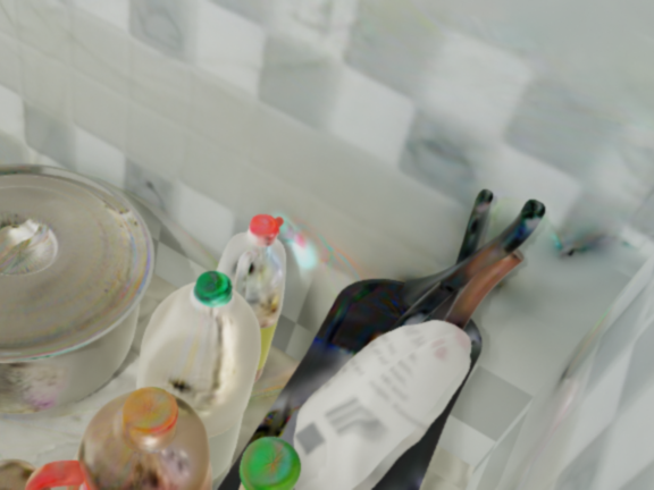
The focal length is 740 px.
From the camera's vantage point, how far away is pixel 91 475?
0.51 meters

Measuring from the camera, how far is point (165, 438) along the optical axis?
502mm

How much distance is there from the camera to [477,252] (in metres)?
0.64

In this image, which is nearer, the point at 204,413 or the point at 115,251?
the point at 204,413

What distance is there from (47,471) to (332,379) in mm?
251

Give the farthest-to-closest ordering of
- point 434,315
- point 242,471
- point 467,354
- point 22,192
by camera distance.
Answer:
point 22,192 > point 434,315 > point 467,354 > point 242,471

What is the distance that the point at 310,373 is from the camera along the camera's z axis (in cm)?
68.8

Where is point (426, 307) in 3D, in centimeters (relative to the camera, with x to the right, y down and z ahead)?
(8.8, 5.6, 66.0)

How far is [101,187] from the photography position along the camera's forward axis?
847 mm

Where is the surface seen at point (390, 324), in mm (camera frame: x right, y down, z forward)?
(59, 75, 698)

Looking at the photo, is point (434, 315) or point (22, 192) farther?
point (22, 192)

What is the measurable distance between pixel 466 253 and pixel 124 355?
16.21 inches

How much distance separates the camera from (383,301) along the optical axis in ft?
2.36

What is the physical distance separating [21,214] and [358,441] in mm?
439

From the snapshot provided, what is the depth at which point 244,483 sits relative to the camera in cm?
51.2

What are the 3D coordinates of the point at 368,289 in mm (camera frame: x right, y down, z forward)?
(41, 44, 728)

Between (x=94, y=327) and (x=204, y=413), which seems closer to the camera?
(x=204, y=413)

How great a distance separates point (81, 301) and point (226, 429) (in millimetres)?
203

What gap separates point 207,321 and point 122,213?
0.30 m

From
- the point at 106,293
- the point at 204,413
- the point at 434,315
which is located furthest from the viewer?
the point at 106,293

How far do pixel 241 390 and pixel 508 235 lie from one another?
25.4cm

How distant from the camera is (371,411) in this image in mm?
601

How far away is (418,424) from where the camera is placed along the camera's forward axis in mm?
579
